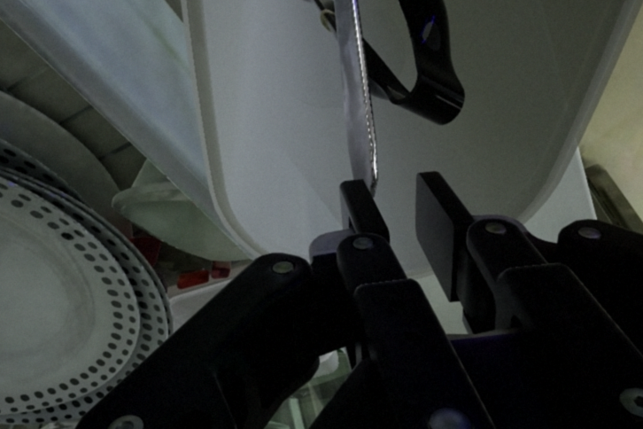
Getting the TCP in line with the table knife takes 3 millimeters left and 24 millimeters up.
As shown by the wrist cam, the gripper reaches the red block near <195, 277> in aim by moving down.
The forward distance from the fingertips along the gripper's axis to the red block near <195, 277> is 250 millimeters.
The point at <84, 363> is located 337 millimeters from the end effector's fingertips.
Depth-wise, along the approach, the table knife lies in front of the fingers by 47 millimeters.
The left/right displacement of the red block near <195, 277> relative to the tool tip is 99 millimeters left.
